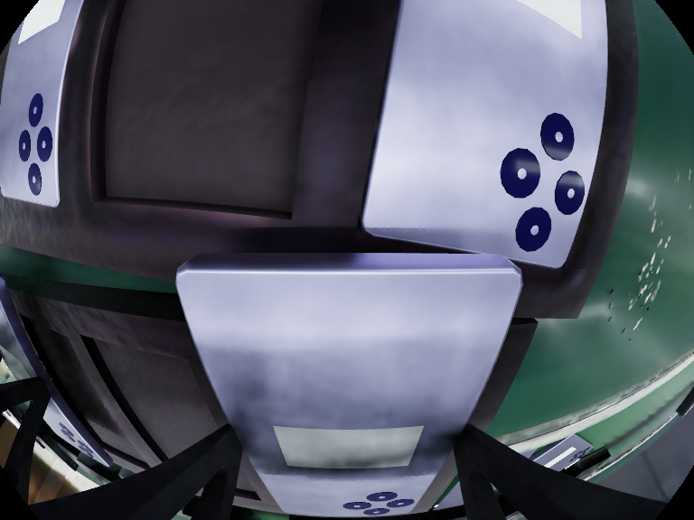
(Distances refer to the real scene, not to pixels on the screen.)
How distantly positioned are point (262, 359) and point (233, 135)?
0.199ft

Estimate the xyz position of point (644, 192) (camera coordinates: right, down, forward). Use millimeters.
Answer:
(160, -36, 84)

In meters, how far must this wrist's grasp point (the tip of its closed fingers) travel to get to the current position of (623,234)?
0.164

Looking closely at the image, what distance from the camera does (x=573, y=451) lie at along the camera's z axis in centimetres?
20.4

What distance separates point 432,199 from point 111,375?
0.618 ft

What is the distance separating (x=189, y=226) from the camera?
0.072m

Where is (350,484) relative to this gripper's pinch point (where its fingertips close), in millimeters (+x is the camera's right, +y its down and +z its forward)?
(1, 31, 10)

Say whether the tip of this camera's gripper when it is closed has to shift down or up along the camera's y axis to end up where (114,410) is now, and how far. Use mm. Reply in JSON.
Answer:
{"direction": "down", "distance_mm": 37}

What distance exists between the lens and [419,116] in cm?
6.0

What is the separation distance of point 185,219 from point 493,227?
89 mm

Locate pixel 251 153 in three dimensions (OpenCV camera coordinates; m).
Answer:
(-0.027, -0.030, 0.072)

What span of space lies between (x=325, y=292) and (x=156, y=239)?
0.062m

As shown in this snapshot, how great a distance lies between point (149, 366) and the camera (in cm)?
10.8

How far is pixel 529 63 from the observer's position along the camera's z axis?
0.169 ft

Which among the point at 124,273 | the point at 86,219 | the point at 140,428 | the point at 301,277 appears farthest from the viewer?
the point at 140,428

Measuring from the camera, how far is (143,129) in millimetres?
66

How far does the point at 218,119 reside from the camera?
0.067 metres

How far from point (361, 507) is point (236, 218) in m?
0.146

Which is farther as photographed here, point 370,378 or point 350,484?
point 350,484

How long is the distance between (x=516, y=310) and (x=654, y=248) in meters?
0.137

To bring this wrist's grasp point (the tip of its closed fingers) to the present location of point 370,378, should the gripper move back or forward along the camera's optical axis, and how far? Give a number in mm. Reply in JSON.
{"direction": "back", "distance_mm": 17}

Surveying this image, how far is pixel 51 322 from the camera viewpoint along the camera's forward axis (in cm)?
9.2

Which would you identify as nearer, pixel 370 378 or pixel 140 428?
pixel 370 378

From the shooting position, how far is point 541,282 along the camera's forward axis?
0.080 meters

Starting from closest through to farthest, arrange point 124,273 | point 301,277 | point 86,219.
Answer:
point 301,277
point 86,219
point 124,273

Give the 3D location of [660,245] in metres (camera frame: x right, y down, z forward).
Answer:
(0.202, -0.010, 0.096)

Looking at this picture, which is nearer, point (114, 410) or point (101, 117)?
point (101, 117)
